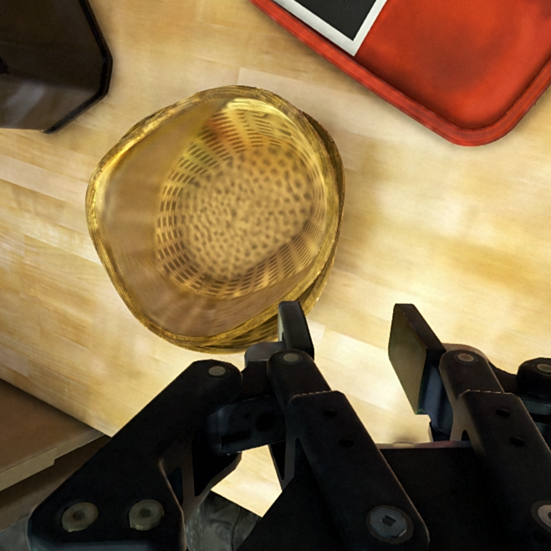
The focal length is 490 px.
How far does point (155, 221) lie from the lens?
0.433 meters

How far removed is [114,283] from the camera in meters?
0.411

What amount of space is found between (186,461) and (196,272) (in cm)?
35.2

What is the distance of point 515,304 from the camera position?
360mm

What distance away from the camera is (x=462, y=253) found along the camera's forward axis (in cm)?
36.7

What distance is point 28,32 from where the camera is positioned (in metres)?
0.380

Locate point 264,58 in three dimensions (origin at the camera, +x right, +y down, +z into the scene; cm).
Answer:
(-0.8, -16.8, 39.7)

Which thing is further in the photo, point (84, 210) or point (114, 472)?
point (84, 210)

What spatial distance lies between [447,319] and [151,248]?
25.4 centimetres

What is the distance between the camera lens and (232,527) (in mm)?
1861

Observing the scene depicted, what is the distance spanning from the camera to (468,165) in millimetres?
353

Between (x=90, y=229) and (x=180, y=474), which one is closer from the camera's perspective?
(x=180, y=474)

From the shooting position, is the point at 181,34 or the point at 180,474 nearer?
the point at 180,474

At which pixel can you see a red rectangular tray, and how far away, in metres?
(504, 10), 0.323 metres

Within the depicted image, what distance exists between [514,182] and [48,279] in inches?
18.57

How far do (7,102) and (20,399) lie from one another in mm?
369

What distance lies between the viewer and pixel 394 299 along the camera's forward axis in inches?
15.60

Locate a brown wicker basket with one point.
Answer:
(201, 182)

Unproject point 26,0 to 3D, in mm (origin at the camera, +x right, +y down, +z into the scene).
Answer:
(-187, -206, 389)
